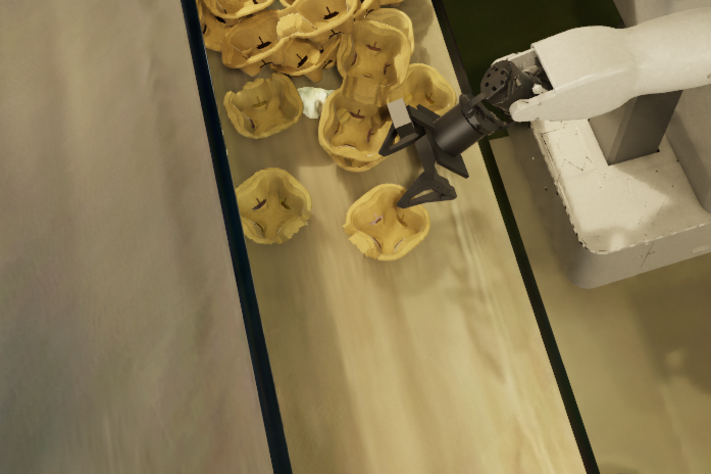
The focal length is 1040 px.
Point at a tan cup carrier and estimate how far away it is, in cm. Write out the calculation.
Position in the image: (365, 96)
Edge pixels: (347, 158), (382, 23)
Span in the image = √((382 − 347)² + (158 − 23)²) = 139 px
True span ≈ 21.7 cm
Distance from the camera = focal length × true span / span in the image = 1040 × 21.7 / 139 = 162.4 cm
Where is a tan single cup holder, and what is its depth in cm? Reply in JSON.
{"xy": [266, 184], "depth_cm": 151.6}
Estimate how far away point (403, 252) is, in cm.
145.3
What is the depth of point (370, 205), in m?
1.49
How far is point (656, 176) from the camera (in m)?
2.21
